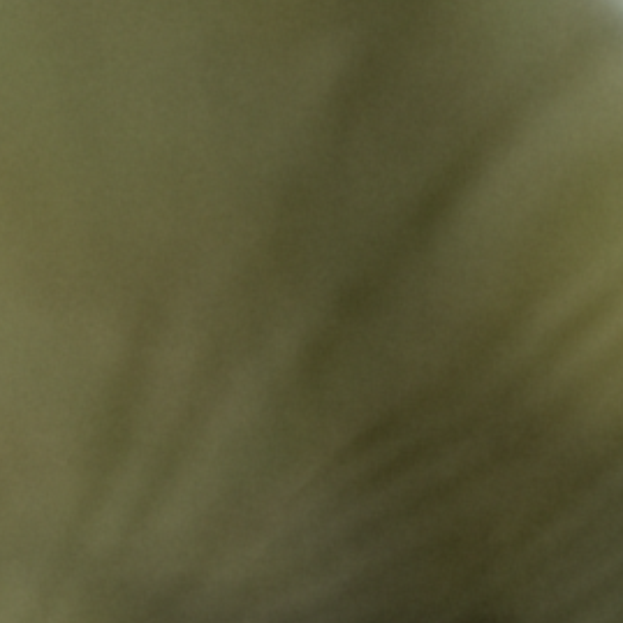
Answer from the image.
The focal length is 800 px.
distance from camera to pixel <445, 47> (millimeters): 64
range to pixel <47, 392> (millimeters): 87
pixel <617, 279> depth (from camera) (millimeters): 70
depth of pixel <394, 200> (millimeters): 70
